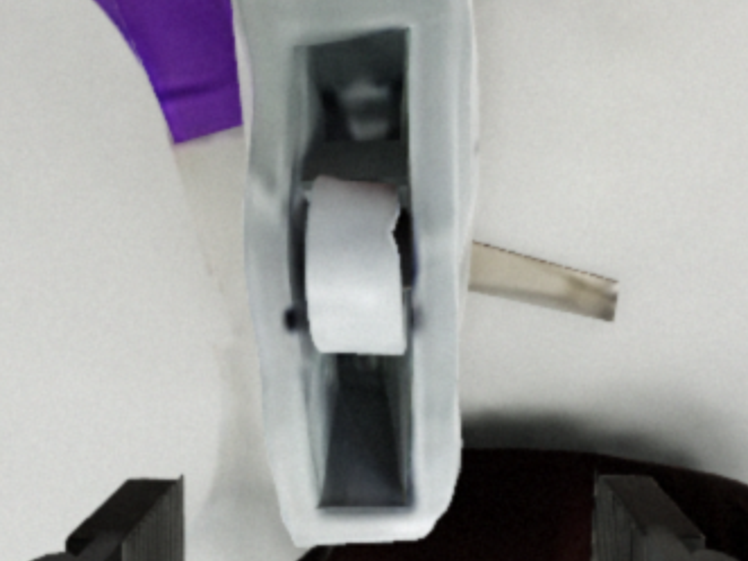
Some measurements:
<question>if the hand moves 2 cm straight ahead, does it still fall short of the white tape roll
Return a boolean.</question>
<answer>true</answer>
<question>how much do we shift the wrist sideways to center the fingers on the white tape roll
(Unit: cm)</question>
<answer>0.7 cm left</answer>
